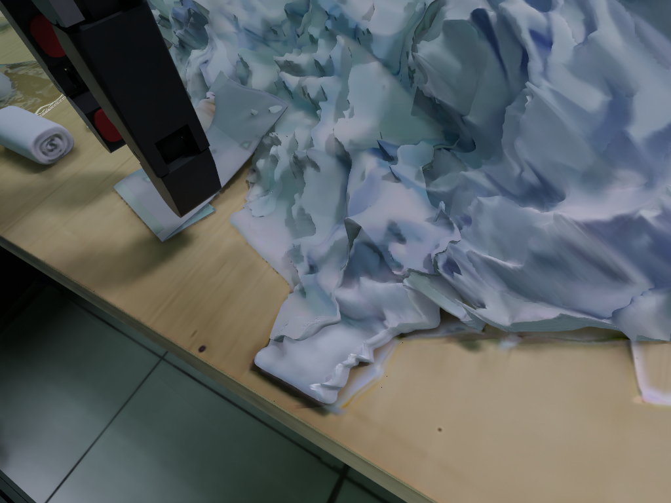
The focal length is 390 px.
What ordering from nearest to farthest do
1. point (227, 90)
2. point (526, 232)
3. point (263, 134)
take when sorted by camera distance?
point (526, 232), point (263, 134), point (227, 90)

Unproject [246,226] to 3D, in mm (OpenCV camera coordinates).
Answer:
(-80, -22, 347)

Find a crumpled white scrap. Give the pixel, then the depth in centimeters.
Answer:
(383, 315), 27.4 centimeters

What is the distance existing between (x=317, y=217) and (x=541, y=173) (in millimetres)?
159

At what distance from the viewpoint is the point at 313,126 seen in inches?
13.27

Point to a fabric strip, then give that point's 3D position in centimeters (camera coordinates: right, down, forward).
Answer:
[236,127], at (-9.6, -12.1, 37.9)

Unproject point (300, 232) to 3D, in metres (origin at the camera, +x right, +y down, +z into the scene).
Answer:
(-0.029, -0.016, 0.325)

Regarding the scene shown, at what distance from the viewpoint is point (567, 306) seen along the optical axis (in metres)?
0.26

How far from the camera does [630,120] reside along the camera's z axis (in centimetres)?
23.4

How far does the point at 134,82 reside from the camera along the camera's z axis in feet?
0.67

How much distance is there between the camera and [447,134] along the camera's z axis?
0.28m

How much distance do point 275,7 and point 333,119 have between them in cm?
17.6

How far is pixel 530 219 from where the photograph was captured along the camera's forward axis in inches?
9.75

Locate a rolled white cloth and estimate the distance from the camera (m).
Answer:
[56,141], 0.409 m

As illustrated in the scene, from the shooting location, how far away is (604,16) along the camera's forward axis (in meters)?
0.22

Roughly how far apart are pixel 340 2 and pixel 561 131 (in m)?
0.21

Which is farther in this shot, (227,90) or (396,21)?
(227,90)

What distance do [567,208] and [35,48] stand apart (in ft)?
1.20

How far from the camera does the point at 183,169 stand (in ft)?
0.84

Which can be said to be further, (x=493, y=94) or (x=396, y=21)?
(x=396, y=21)
